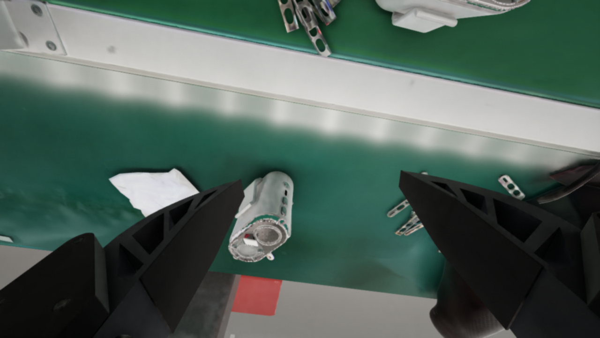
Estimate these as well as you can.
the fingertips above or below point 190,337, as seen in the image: Above.
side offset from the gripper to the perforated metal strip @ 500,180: Right by 21.7 centimetres.
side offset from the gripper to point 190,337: Left by 17.6 centimetres.
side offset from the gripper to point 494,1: Right by 8.2 centimetres.
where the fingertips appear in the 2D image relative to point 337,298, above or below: Above.
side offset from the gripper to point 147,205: Left by 20.7 centimetres.
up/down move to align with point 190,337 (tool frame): Down by 29.8 centimetres.
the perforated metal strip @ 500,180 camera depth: 25.1 centimetres.
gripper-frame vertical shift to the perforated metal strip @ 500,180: Down by 5.6 centimetres.
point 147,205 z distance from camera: 27.2 centimetres.
